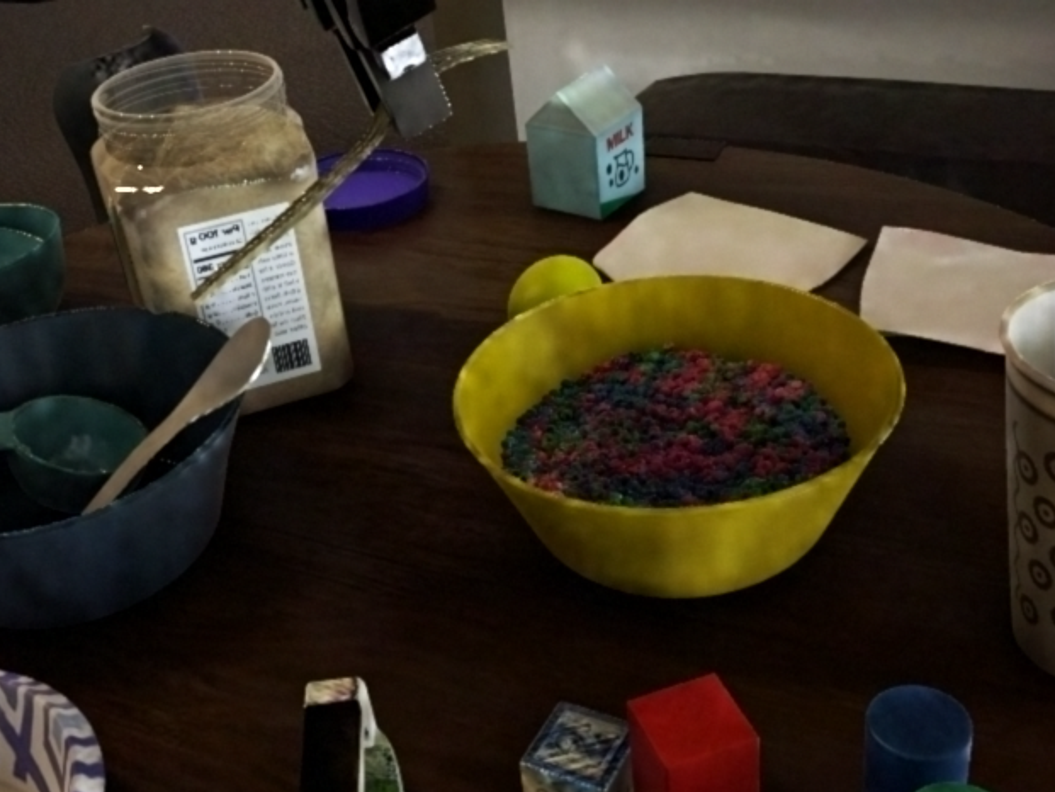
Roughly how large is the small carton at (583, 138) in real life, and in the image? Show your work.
Physical span ≈ 8.2 cm
Edges: (581, 76), (587, 217)
Apparent span = √((587 - 581)² + (217 - 76)²) = 141 px
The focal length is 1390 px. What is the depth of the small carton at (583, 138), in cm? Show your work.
Depth = focal length · physical span / apparent span = 1390 · 8.2 / 141 = 80.8 cm
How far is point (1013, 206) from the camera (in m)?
1.546
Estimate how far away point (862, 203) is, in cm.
80.8
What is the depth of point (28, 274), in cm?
73.9
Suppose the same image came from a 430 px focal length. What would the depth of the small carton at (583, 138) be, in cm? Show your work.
Depth = focal length · physical span / apparent span = 430 · 8.2 / 141 = 25.0 cm
